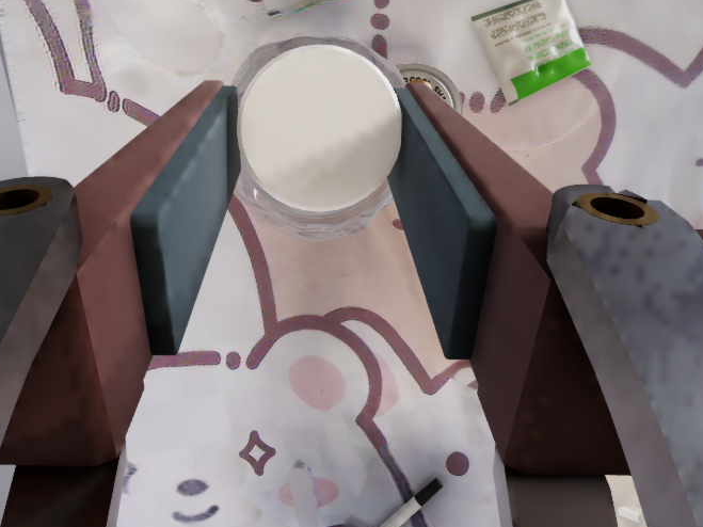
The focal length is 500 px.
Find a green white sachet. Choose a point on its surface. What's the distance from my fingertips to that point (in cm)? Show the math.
Where the fingertips would meet: at (313, 130), depth: about 10.9 cm
Green white sachet: at (541, 31), depth: about 37.4 cm
Ahead = object depth - fingertip depth = 37.4 - 10.9 = 26.5 cm
Right of the fingertips: about 17.3 cm
Down from the fingertips: about -10.7 cm
Straight-line distance = sqrt(ahead^2 + right^2 + down^2) = sqrt(26.5^2 + 17.3^2 + (-10.7)^2) = 33.4 cm
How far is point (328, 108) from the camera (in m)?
0.092
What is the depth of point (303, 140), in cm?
9.2
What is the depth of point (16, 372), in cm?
2.9
